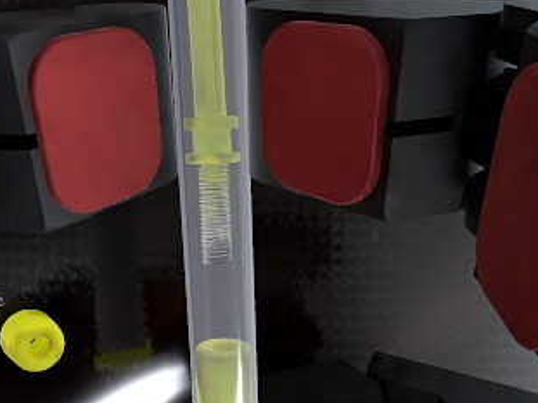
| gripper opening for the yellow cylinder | 1.8 centimeters |
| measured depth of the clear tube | 14.3 centimeters |
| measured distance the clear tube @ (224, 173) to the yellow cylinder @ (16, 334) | 7.0 centimeters |
